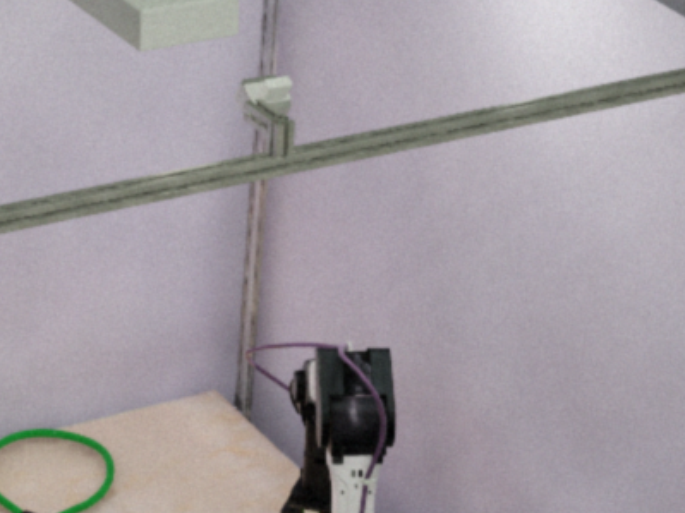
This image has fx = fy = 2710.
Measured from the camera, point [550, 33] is 3.29 metres away.
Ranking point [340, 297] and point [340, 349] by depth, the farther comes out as point [340, 297].
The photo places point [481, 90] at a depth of 3.45 metres.
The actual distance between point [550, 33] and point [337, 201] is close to 0.61 metres.
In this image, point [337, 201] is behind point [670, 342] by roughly 0.62 metres.
